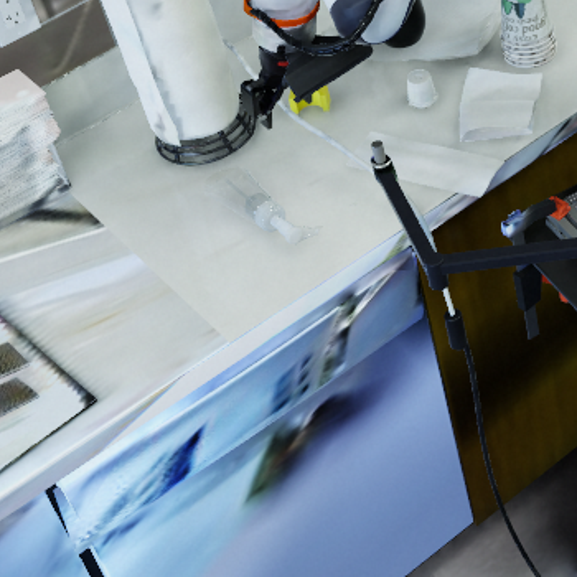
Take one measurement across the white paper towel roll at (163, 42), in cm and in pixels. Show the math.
Real span ≈ 14.9 cm
Endpoints: (123, 57), (217, 23)
Span in pixels = √((217 − 123)² + (57 − 23)²) = 100 px
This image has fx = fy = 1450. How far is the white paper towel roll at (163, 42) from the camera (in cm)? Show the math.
Distance = focal length × real span / span in pixels = 1450 × 14.9 / 100 = 216.1 cm
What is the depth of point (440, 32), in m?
2.453
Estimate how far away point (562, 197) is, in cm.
225.4
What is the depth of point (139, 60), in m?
2.163
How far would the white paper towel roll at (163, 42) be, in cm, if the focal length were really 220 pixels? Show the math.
Distance = focal length × real span / span in pixels = 220 × 14.9 / 100 = 32.8 cm
